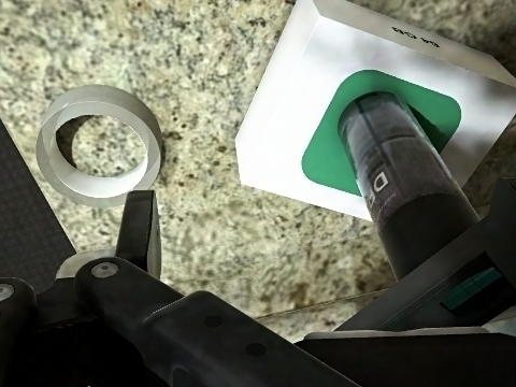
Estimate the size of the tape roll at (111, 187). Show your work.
Real size ≈ 9.9 cm
Edges: (35, 146), (162, 146)
Size in the image = 162 − 35 = 127 px
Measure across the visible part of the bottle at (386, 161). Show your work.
Real size ≈ 4.9 cm
Edges: (354, 176), (431, 142)
Size in the image = √((431 − 354)² + (176 − 142)²) = 84 px
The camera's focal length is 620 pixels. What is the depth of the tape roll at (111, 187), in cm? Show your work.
Depth = focal length × real size / size in the image = 620 × 9.9 / 127 = 48.3 cm
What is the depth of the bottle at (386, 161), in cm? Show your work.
Depth = focal length × real size / size in the image = 620 × 4.9 / 84 = 36.2 cm
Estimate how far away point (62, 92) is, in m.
0.490
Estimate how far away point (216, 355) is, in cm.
8.5
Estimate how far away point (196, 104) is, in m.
0.499
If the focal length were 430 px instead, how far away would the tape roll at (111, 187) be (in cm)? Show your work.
Depth = focal length × real size / size in the image = 430 × 9.9 / 127 = 33.5 cm
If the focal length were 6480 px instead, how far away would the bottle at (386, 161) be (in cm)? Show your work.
Depth = focal length × real size / size in the image = 6480 × 4.9 / 84 = 378.0 cm
